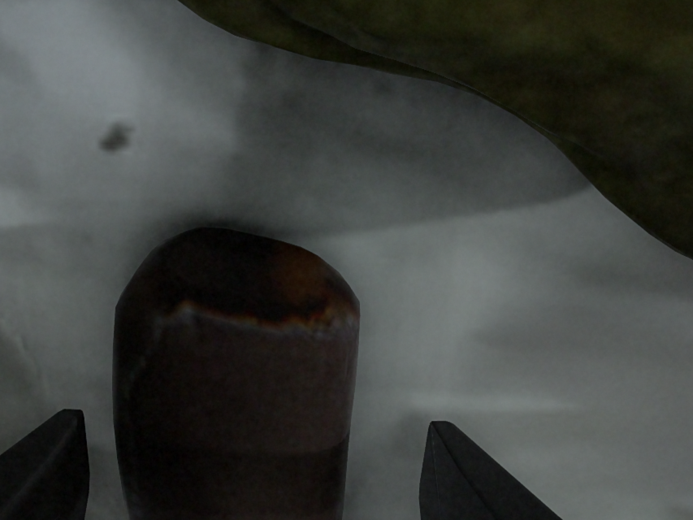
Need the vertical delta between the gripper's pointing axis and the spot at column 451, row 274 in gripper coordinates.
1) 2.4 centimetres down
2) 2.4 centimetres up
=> 2) 2.4 centimetres up
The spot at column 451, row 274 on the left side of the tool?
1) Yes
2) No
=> 2) No
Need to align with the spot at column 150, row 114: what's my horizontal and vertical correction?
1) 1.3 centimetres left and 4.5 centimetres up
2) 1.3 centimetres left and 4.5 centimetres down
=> 1) 1.3 centimetres left and 4.5 centimetres up
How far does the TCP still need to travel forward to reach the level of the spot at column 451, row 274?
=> 0.8 centimetres
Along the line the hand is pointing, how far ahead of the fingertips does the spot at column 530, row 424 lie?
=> 0.6 centimetres
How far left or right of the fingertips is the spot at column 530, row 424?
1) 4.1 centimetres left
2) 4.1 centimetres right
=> 2) 4.1 centimetres right
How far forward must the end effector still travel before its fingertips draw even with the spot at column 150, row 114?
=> 1.3 centimetres
